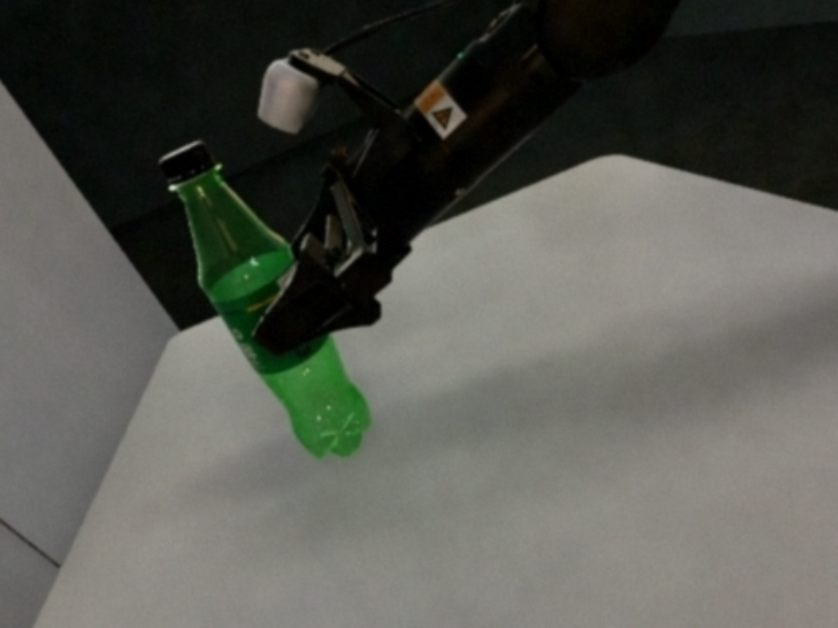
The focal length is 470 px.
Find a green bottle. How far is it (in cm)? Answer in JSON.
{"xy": [299, 381], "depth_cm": 31.5}
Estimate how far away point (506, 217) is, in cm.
60.8
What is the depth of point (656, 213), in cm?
47.9
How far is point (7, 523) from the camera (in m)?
0.35
